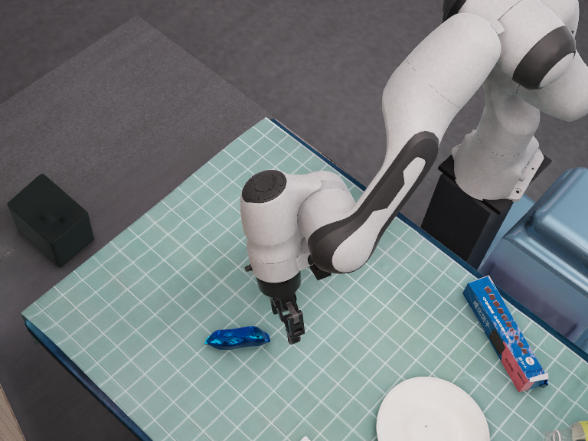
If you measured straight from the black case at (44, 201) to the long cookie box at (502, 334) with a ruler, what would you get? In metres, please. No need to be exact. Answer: 1.4
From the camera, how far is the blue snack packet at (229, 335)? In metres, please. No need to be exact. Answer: 1.5
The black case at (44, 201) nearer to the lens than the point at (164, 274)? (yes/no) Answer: no
